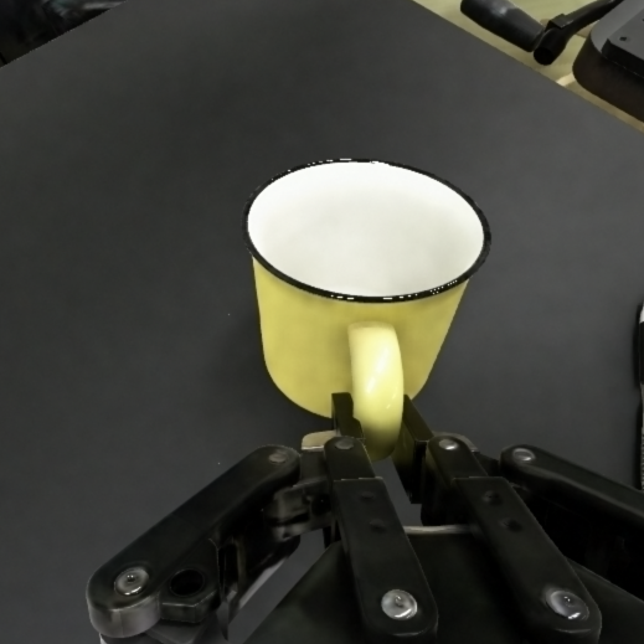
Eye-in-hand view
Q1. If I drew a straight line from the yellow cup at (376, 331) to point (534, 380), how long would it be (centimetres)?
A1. 14.2 cm

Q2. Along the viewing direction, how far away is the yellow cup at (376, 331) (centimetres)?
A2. 15.4 cm

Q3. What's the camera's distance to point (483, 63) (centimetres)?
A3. 36.4 cm

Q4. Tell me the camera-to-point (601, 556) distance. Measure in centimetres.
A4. 10.6 cm

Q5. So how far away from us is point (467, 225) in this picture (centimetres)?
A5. 19.1 cm

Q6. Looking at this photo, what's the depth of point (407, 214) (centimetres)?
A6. 21.9 cm

